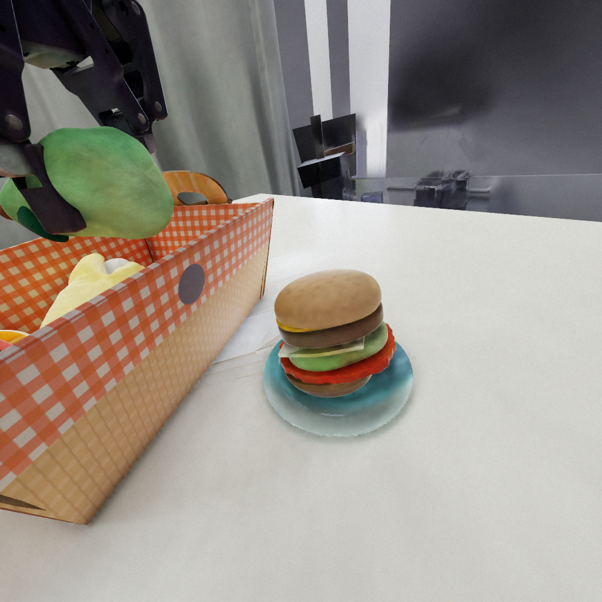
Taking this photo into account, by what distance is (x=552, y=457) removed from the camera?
0.434 ft

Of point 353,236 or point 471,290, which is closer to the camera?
point 471,290

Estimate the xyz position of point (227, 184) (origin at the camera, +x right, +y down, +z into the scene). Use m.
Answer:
(-0.259, -0.408, 0.967)

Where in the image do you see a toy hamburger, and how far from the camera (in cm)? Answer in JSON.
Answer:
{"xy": [358, 293], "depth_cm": 15.1}

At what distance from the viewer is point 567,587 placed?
3.81 inches

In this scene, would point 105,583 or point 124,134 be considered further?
point 124,134

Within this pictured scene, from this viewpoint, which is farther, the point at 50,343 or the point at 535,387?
the point at 535,387

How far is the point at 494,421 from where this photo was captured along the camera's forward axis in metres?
0.151

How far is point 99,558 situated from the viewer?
4.76 inches

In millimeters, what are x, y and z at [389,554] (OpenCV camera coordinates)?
(35, 101, 110)

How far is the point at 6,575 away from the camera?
120 mm

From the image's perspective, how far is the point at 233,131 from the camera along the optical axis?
912 mm

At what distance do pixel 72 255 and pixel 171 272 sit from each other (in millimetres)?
180

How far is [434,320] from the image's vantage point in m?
0.233

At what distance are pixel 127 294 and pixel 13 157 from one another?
0.222ft

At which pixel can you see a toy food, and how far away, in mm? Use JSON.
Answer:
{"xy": [342, 359], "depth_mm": 158}

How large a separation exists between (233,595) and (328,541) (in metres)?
0.041

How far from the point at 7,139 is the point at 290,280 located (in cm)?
24.9

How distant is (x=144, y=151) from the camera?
156mm

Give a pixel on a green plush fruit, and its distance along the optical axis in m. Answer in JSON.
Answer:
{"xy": [93, 157], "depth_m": 0.124}
